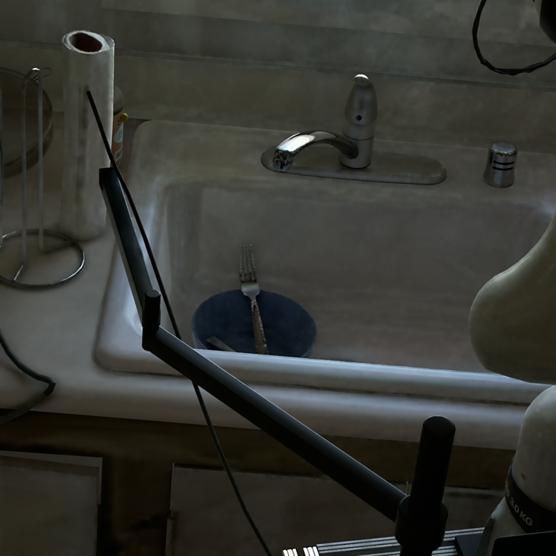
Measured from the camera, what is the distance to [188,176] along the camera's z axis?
95.86 inches

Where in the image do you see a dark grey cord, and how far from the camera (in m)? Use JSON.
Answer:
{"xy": [31, 405], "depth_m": 2.062}

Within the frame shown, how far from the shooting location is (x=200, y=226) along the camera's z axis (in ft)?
8.104

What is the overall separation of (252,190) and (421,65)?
31.2cm

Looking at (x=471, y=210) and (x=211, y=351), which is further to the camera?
(x=471, y=210)

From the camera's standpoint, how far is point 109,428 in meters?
2.118

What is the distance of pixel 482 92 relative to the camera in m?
2.535

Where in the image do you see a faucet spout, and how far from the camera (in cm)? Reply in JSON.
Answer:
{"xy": [296, 144], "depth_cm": 224.1}

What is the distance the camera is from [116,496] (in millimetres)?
2184

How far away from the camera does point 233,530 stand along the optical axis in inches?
87.02

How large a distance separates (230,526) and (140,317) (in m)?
0.559

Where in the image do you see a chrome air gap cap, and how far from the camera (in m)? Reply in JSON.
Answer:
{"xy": [500, 170], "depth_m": 2.457}

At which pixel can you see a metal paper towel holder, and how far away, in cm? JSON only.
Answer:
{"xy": [24, 220], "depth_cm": 221.1}

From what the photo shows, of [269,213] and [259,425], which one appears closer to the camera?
[259,425]

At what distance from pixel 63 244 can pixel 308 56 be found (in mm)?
482

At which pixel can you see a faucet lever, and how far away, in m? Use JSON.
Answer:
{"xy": [360, 97], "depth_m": 2.398}

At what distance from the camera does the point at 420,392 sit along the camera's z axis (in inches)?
83.17

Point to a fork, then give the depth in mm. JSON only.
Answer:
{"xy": [246, 288], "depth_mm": 2445}

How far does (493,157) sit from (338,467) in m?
0.956

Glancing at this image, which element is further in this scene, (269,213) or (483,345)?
(269,213)

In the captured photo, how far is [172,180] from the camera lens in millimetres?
2422

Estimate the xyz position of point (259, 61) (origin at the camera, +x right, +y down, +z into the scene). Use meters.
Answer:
(-0.026, -0.307, 2.533)

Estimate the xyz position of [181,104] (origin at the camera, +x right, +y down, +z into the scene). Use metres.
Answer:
(-0.139, -0.249, 2.562)
